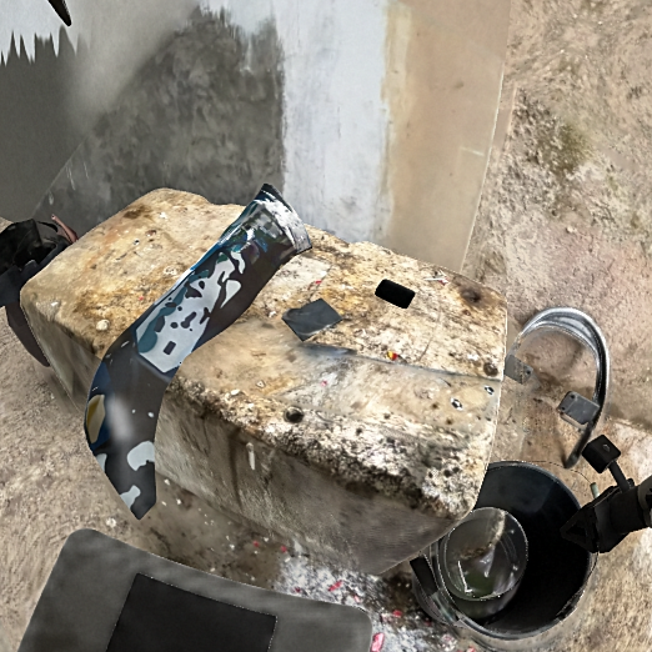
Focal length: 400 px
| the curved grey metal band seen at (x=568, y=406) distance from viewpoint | 80 centimeters. |
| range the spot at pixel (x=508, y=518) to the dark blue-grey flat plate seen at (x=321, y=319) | 52 centimeters. |
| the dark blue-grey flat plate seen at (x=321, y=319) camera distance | 54 centimeters. |
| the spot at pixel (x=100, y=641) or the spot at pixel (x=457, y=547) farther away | The spot at pixel (x=457, y=547). |
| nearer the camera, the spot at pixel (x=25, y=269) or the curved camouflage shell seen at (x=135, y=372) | The curved camouflage shell seen at (x=135, y=372). |
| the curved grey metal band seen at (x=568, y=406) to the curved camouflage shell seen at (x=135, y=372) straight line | 89 centimeters. |
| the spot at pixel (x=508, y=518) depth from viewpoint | 63 centimeters. |
